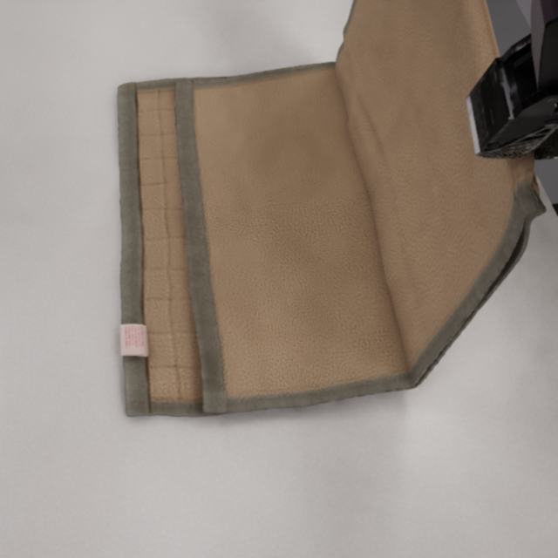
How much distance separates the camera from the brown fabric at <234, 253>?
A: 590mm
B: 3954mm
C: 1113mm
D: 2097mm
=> A
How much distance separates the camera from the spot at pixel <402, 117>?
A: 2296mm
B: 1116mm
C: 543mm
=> C
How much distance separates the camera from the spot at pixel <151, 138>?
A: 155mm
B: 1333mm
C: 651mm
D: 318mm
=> C
